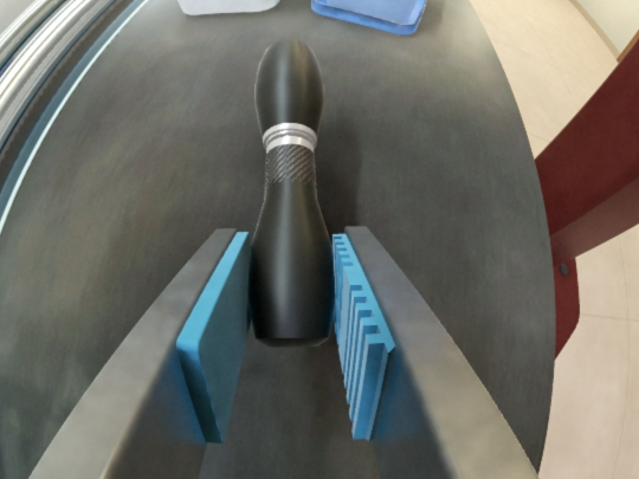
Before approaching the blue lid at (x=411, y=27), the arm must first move 8 centimetres to the right and 12 centimetres up.
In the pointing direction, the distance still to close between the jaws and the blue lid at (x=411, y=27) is 13 centimetres.
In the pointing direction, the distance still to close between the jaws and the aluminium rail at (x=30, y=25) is 18 centimetres.
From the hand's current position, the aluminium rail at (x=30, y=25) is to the left.
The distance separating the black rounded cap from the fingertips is 4 centimetres.
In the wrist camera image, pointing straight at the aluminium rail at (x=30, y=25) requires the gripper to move up.
